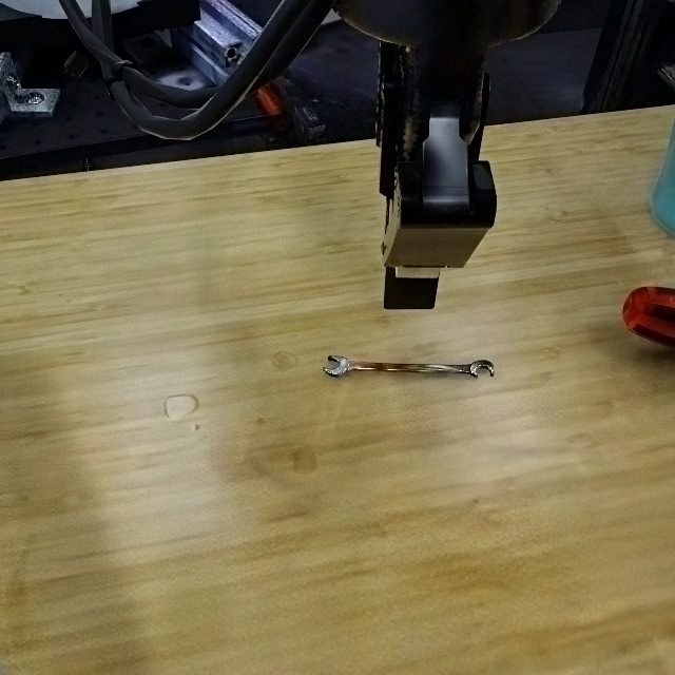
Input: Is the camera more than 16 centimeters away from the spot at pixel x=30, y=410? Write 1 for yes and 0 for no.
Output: 1
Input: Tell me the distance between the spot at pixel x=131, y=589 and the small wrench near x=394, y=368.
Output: roughly 16.3 centimeters
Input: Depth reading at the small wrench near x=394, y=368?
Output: roughly 38.0 centimeters
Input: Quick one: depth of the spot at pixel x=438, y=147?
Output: roughly 21.8 centimeters
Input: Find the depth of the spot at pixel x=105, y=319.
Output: roughly 40.5 centimeters
